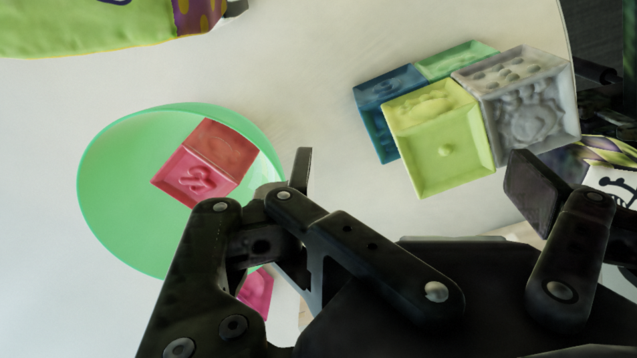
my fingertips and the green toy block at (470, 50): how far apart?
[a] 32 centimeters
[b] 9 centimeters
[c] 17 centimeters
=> [c] 17 centimeters
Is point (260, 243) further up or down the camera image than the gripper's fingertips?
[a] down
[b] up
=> [a] down
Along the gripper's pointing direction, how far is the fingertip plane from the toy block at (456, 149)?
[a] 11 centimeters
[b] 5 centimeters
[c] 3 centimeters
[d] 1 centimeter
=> [b] 5 centimeters
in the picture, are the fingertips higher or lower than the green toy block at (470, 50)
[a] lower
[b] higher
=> [a] lower
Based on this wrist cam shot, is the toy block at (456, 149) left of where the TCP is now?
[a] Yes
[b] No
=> [b] No
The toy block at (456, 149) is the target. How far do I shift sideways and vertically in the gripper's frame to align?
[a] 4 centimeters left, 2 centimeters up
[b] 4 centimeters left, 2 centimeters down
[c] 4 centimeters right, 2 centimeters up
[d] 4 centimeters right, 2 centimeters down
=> [d] 4 centimeters right, 2 centimeters down
